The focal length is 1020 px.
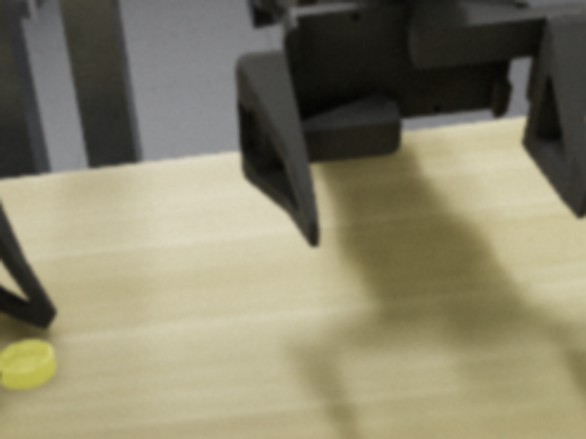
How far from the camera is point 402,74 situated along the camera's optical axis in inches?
18.24

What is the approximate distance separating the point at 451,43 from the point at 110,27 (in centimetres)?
51.0

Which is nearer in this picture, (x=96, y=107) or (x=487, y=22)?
(x=487, y=22)

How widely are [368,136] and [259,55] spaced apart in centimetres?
7.3

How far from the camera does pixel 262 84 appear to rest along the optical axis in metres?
0.41

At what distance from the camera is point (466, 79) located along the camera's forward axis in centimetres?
47.1

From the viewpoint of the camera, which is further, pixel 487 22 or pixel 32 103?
pixel 32 103

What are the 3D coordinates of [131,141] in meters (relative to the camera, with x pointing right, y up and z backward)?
(-0.148, 0.072, -0.924)

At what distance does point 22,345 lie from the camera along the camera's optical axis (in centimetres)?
52.3

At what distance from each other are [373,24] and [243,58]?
64 millimetres

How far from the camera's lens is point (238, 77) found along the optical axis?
0.41m

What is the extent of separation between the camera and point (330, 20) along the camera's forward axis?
17.14 inches

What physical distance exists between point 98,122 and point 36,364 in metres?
0.43

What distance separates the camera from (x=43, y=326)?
53.5 centimetres

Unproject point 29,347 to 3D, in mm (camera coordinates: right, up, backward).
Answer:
(-138, -67, -524)

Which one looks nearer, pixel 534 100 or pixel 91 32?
pixel 534 100

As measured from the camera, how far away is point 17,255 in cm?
52.4

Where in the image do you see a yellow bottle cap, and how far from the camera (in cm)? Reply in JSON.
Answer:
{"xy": [39, 359], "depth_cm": 52.4}
